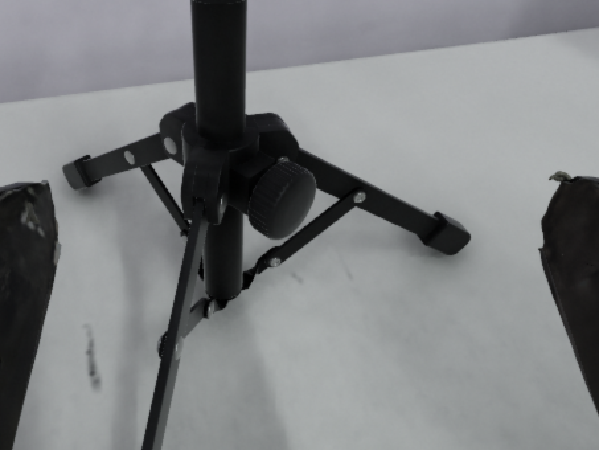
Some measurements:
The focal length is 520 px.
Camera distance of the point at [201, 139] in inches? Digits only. 6
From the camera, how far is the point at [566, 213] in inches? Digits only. 3
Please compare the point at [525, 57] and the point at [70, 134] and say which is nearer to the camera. point at [70, 134]
